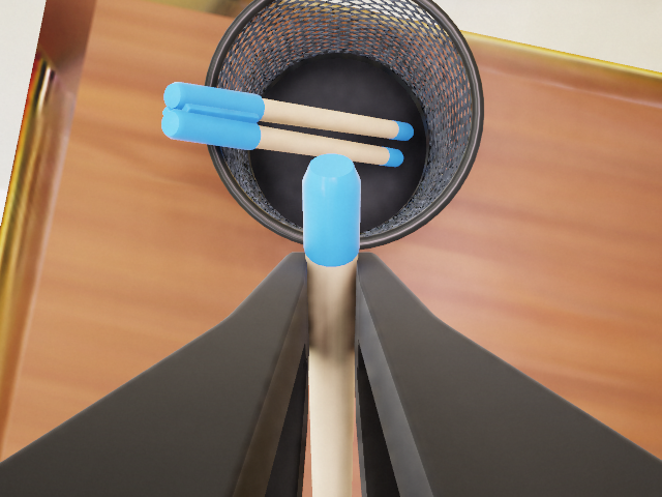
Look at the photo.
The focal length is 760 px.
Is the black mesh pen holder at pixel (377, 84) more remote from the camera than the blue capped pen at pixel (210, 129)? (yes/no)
Yes.
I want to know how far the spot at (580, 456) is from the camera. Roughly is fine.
The camera is 5cm from the spot at (580, 456).
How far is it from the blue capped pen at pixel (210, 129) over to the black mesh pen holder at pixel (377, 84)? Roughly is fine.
They're about 13cm apart.
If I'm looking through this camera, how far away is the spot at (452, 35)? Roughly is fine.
25cm, roughly.
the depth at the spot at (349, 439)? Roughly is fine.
The spot at (349, 439) sits about 14cm away.
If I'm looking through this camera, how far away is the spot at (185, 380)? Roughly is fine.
Looks like 7cm.
